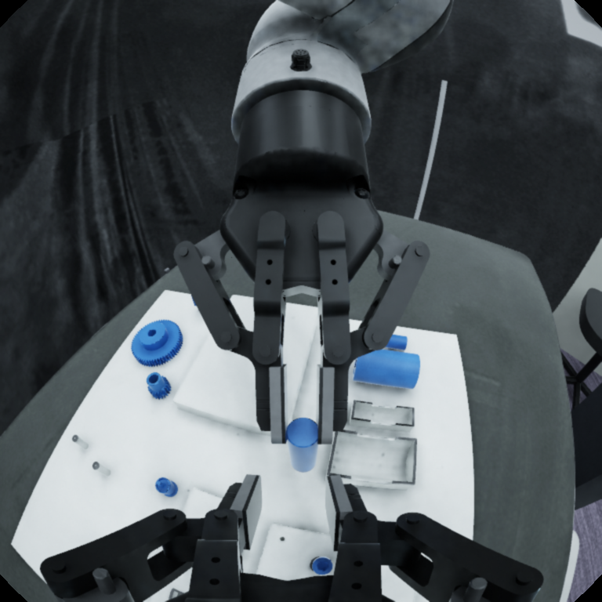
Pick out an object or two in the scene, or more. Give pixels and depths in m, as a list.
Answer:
- blue peg (299,429): 0.124 m
- small blue gear (160,387): 0.231 m
- large blue gear (147,340): 0.265 m
- large blue cylinder (395,368): 0.230 m

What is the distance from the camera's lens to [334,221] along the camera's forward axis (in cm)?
12.3

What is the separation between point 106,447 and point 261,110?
291mm

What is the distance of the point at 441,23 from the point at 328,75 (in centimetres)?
9.6

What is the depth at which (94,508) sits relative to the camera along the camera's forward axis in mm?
144

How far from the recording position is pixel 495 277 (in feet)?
1.30

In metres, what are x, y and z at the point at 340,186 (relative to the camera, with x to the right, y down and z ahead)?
(0.020, -0.057, 0.132)

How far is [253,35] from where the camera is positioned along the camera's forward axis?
5.64 inches

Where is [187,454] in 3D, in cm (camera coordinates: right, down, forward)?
(-9.5, 12.8, 19.7)

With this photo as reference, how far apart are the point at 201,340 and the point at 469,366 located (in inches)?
11.81

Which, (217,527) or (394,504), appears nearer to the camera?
(217,527)

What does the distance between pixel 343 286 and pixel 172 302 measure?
0.29 meters

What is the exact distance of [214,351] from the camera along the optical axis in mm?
266

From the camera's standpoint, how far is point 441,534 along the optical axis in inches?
2.37

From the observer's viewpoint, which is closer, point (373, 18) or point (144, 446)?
point (373, 18)

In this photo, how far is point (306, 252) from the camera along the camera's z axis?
0.425ft

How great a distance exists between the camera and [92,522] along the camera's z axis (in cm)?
13.4

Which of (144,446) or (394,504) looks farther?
(144,446)
